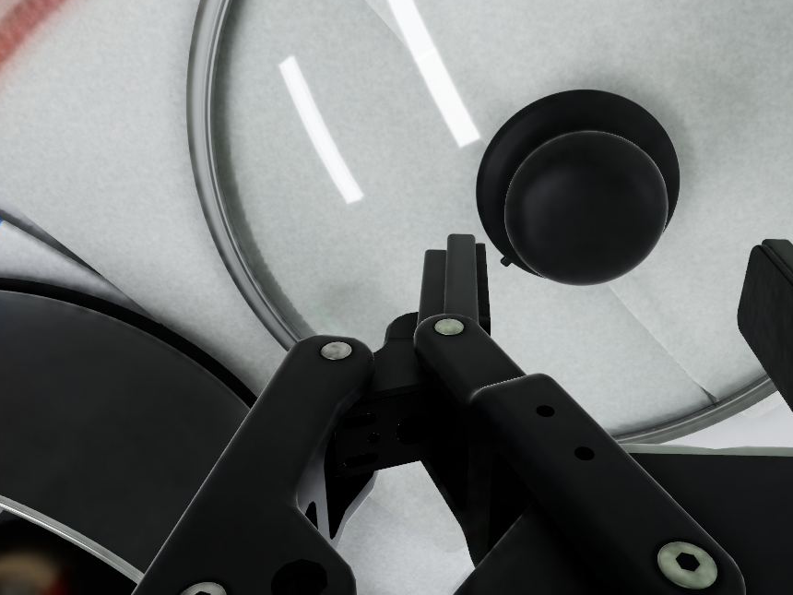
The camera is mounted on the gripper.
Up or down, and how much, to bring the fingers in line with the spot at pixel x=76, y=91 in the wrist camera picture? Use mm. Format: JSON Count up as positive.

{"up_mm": 23}

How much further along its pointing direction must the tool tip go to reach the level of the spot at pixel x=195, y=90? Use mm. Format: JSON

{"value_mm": 71}

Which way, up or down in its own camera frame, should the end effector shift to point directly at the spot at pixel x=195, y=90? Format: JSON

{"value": "up"}

